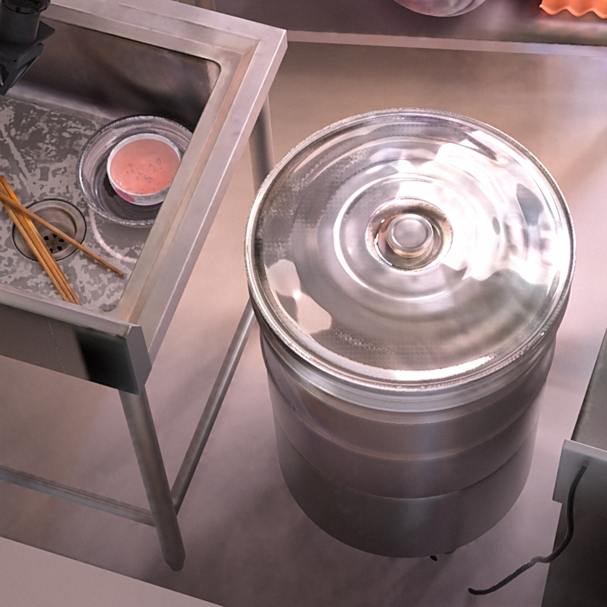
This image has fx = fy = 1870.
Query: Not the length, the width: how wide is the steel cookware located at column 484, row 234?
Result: 47 centimeters or so.
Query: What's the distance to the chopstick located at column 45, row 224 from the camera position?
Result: It's roughly 291 centimeters from the lens.
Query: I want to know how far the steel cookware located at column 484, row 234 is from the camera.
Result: I'd say 263 centimeters.
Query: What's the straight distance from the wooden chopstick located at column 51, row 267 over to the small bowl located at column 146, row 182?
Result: Just about 20 centimeters.
